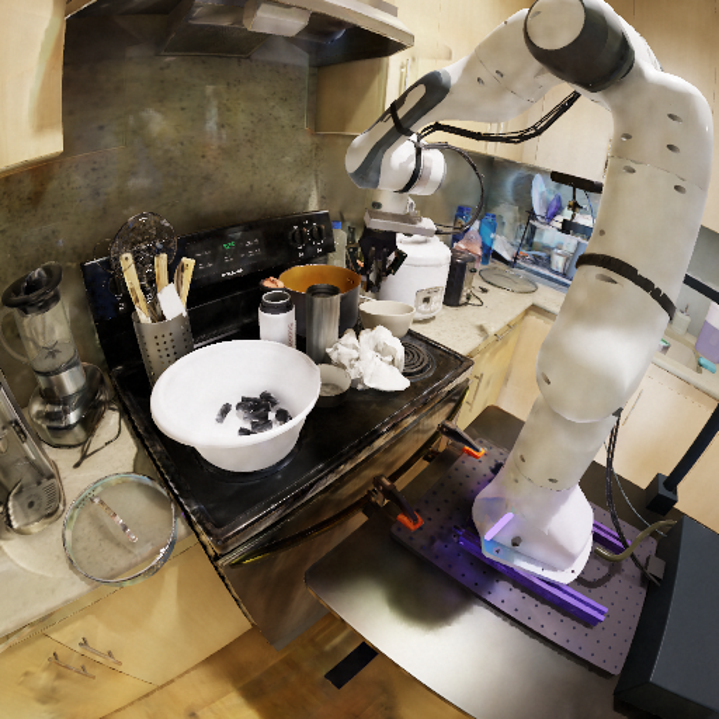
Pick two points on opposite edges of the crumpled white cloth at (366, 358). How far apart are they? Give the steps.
True size ≈ 13.1 cm
Edges: (364, 330), (369, 387)
Size in the image = √((369 − 364)² + (387 − 330)²) = 57 px
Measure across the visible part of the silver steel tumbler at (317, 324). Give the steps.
True size ≈ 7.2 cm
Edges: (306, 324), (338, 324)
Size in the image = 338 − 306 = 32 px
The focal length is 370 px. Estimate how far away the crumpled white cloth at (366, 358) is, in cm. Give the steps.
Distance from the camera = focal length × true size / size in the image = 370 × 13.1 / 57 = 85.0 cm
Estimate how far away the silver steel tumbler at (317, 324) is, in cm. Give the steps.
Distance from the camera = focal length × true size / size in the image = 370 × 7.2 / 32 = 83.2 cm
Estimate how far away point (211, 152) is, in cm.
82.5
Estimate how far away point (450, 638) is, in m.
0.400
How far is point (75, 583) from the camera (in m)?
0.389
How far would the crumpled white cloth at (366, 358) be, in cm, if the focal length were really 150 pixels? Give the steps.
Distance from the camera = focal length × true size / size in the image = 150 × 13.1 / 57 = 34.5 cm
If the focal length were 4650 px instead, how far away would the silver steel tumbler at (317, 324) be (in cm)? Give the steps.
Distance from the camera = focal length × true size / size in the image = 4650 × 7.2 / 32 = 1046.2 cm
